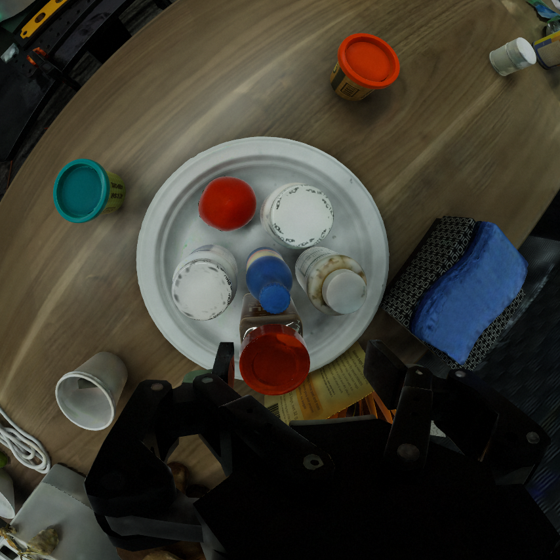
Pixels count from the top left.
### Report the depth value at the spirit level at x=56, y=7. No need to be exact.
28 centimetres

### For my depth test, please say which of the blue sponge at x=495, y=258 and point x=255, y=220 is the farther object.
point x=255, y=220

### How do point x=290, y=168 and point x=456, y=394 compare, which is closer to the camera?
point x=456, y=394

### What's the range from the camera to point x=29, y=69? No need to be exact.
31 centimetres

### How far does the blue sponge at x=495, y=258 sit from the spirit level at x=56, y=7? No need to be exact.
69 centimetres

### Can you tell me which is farther away, point x=402, y=295 or point x=11, y=76?
point x=11, y=76

### Depth estimate for point x=298, y=404, please. No need to be exact.
26 centimetres

